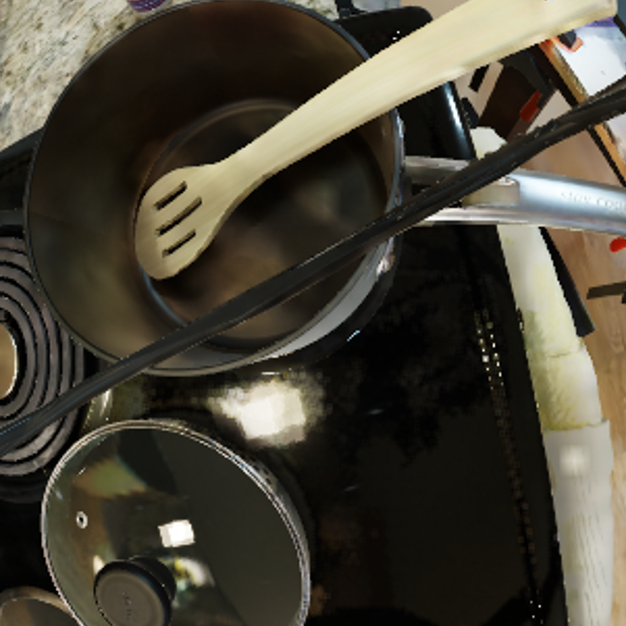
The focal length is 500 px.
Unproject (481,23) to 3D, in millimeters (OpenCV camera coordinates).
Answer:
(54, -104, 150)

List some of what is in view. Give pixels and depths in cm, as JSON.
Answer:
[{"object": "glass lid", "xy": [152, 554], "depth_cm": 27.8}]

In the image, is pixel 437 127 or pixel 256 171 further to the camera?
pixel 437 127

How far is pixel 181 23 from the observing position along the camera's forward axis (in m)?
0.22

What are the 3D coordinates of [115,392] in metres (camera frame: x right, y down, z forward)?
(-0.143, 0.052, 0.339)

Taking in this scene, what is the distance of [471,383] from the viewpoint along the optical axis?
1.001 feet

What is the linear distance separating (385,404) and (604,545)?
0.788 feet

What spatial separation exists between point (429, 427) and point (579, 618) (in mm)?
270

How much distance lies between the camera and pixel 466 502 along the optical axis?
302 millimetres

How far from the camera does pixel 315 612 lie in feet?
1.03

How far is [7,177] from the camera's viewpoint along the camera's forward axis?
362mm

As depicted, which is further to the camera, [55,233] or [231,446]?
[231,446]

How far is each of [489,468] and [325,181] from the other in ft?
0.70

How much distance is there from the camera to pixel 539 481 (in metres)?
0.29

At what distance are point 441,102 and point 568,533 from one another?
0.37 meters

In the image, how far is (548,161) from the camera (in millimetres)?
1169

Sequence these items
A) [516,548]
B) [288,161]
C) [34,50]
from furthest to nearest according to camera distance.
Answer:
[34,50] > [516,548] > [288,161]

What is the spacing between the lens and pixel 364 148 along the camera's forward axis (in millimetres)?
299
